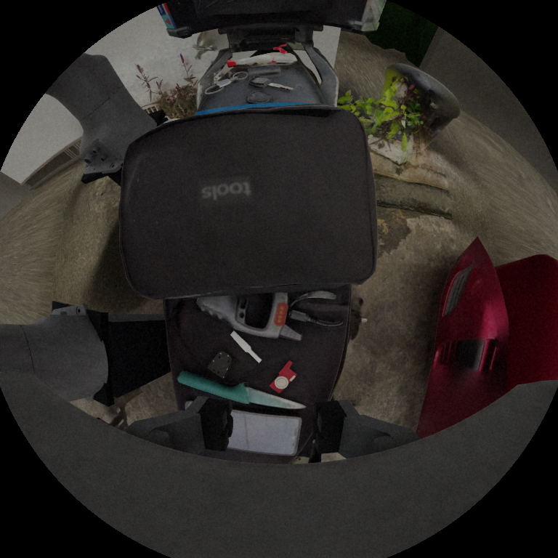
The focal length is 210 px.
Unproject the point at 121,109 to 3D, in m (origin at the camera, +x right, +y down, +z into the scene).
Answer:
(-0.287, -0.310, 0.203)

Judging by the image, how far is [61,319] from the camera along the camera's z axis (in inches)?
7.26

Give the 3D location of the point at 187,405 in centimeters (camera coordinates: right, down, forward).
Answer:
(-13.1, 18.0, 23.5)

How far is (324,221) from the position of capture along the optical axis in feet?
0.471

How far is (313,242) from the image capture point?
14.6 centimetres

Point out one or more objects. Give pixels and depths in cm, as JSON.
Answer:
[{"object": "dark gray tapered plate", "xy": [218, 370], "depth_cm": 24.8}, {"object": "white bottle", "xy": [272, 60], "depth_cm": 22.5}, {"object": "teal handled knife", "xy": [194, 380], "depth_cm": 23.8}, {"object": "dark pouch", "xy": [289, 179], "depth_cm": 12.7}, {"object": "pale rectangular slab", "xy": [279, 439], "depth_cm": 22.7}]

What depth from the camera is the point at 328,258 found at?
155mm

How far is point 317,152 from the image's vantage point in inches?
5.05

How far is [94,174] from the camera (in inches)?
11.45

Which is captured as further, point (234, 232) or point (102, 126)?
point (102, 126)

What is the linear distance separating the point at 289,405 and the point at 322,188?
25.3 cm

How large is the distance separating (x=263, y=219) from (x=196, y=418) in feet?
0.384

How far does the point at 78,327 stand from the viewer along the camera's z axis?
0.210 metres

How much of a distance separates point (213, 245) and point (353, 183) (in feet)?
0.380

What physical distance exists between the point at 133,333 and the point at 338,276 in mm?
380

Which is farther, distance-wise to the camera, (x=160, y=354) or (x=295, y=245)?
(x=160, y=354)

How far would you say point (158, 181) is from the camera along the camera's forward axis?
0.126 m

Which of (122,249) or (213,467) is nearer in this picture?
(213,467)
